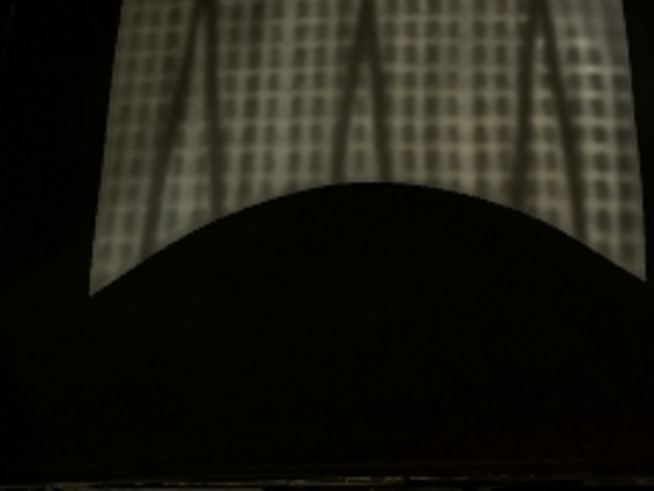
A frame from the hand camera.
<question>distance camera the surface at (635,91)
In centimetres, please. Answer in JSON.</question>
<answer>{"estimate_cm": 14.9}</answer>
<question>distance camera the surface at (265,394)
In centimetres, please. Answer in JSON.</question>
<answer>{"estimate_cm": 13.8}</answer>
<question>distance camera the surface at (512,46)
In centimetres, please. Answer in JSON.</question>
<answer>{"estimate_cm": 15.2}</answer>
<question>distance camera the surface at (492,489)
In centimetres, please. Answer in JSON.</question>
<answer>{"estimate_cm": 15.2}</answer>
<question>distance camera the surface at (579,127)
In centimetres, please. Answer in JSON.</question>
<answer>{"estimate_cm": 14.7}</answer>
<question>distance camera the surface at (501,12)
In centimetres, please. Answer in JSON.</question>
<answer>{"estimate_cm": 15.4}</answer>
